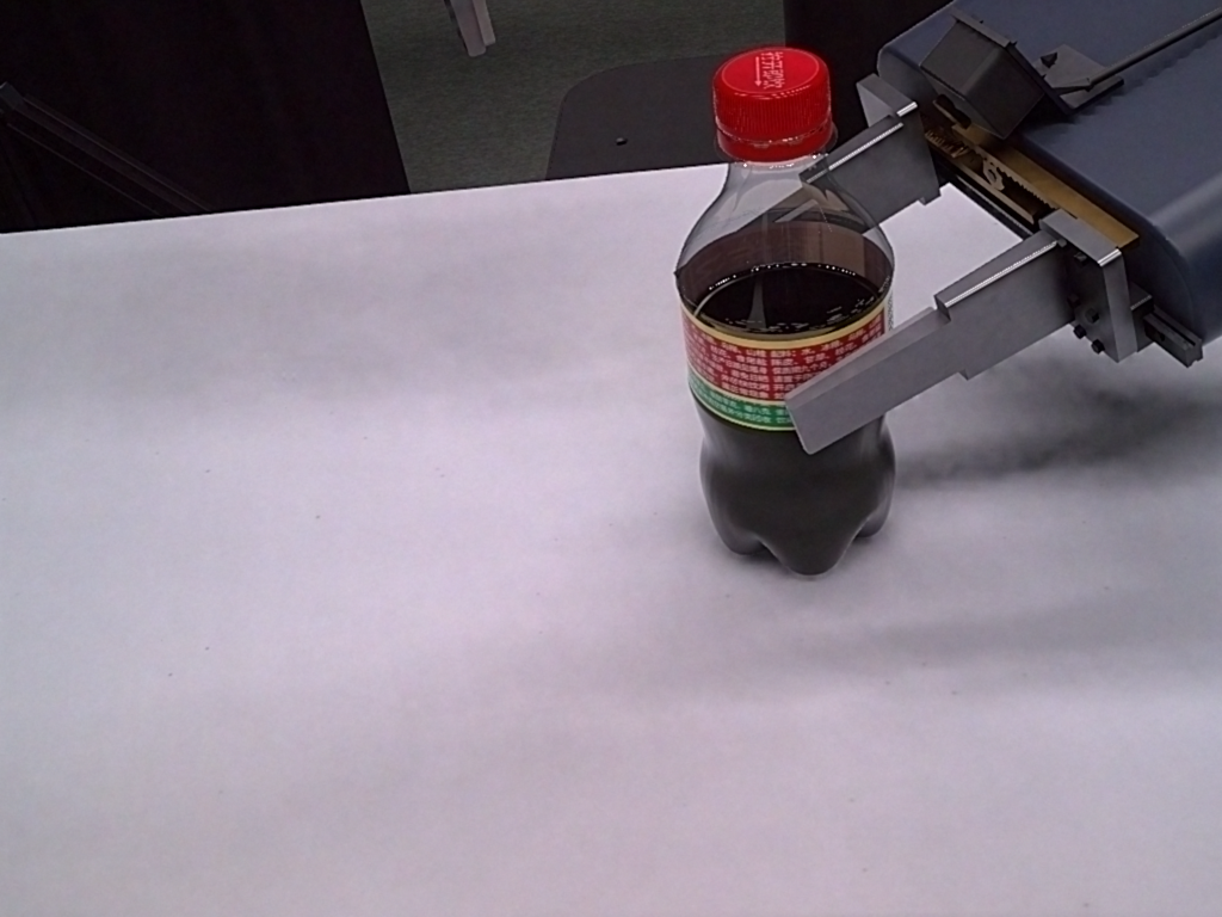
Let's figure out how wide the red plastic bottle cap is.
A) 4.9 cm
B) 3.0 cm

B)

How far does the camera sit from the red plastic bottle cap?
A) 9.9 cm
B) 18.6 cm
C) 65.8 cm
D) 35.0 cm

D)

